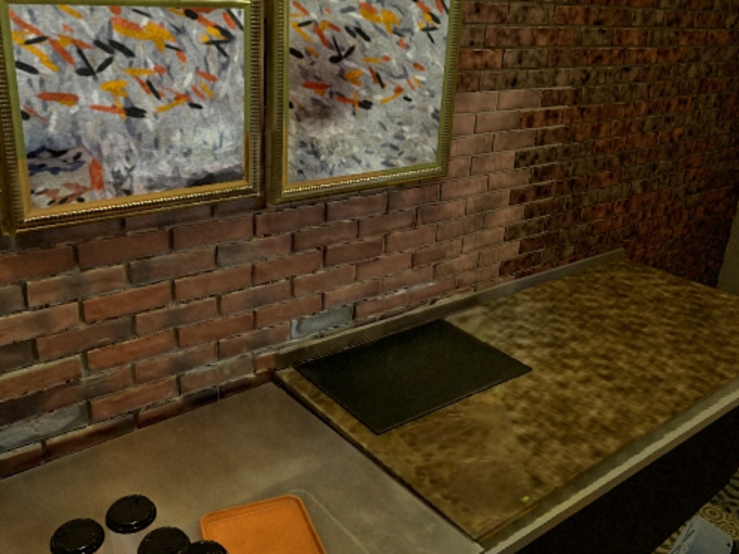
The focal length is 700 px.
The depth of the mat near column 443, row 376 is 2.08 m.
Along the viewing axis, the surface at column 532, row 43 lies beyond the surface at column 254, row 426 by 0.49 m.
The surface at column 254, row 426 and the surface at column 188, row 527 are 0.37 m apart.
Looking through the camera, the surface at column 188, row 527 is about 1.47 m away.
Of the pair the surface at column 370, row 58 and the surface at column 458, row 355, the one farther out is the surface at column 458, row 355.
